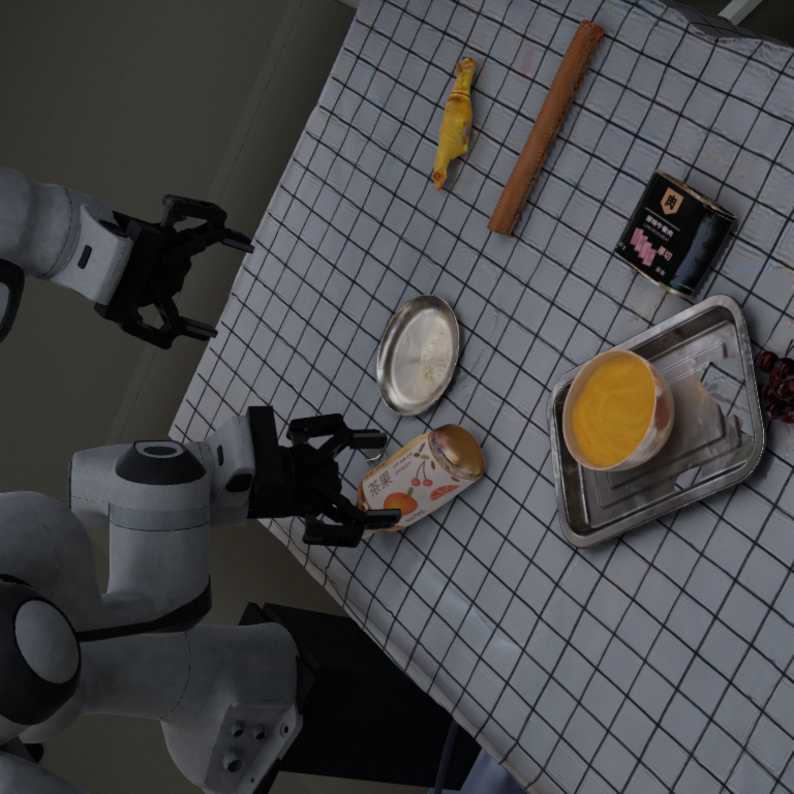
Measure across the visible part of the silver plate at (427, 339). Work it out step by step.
Real span ≈ 13.8 cm
Opposite edges: (402, 415), (433, 294)
Span in pixels = √((433 − 402)² + (415 − 294)²) = 125 px
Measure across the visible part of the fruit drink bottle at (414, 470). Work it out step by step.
Real span ≈ 7.5 cm
Opposite edges: (399, 450), (440, 506)
Span in pixels = √((440 − 399)² + (506 − 450)²) = 69 px
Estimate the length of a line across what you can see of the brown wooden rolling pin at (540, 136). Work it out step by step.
Real span ≈ 23.8 cm
Opposite edges: (497, 232), (593, 23)
Span in pixels = √((593 − 497)² + (232 − 23)²) = 230 px
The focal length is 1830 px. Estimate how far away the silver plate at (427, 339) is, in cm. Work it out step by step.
Depth = focal length × real span ÷ span in pixels = 1830 × 13.8 ÷ 125 = 202.0 cm
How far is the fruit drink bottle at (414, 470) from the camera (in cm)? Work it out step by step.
Depth = focal length × real span ÷ span in pixels = 1830 × 7.5 ÷ 69 = 198.9 cm
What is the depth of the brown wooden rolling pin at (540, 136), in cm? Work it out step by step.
Depth = focal length × real span ÷ span in pixels = 1830 × 23.8 ÷ 230 = 189.4 cm
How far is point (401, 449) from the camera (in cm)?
192.8
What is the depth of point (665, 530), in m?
1.693
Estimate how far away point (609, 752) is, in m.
1.687
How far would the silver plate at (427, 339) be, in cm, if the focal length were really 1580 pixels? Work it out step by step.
Depth = focal length × real span ÷ span in pixels = 1580 × 13.8 ÷ 125 = 174.4 cm
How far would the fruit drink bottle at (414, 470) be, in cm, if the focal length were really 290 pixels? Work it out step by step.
Depth = focal length × real span ÷ span in pixels = 290 × 7.5 ÷ 69 = 31.5 cm
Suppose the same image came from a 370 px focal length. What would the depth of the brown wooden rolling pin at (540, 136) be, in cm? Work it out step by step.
Depth = focal length × real span ÷ span in pixels = 370 × 23.8 ÷ 230 = 38.3 cm
